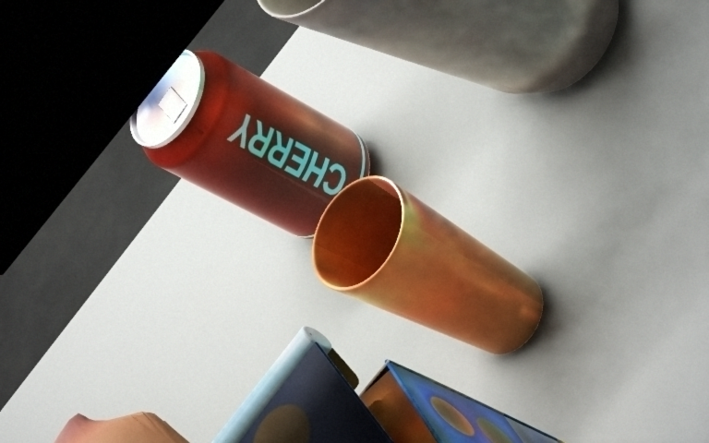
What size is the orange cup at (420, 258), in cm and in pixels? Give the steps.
Physical size ≈ 11.8 cm
Endpoints: (320, 217), (542, 308)
Size in the image = √((542 - 320)² + (308 - 217)²) = 240 px
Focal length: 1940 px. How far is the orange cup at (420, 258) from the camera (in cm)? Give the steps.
Distance from the camera = focal length × physical size / size in the image = 1940 × 11.8 / 240 = 95.4 cm
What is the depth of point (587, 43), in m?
0.944
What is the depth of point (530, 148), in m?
0.975
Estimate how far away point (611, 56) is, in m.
0.959
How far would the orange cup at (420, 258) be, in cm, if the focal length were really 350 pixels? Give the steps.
Distance from the camera = focal length × physical size / size in the image = 350 × 11.8 / 240 = 17.2 cm
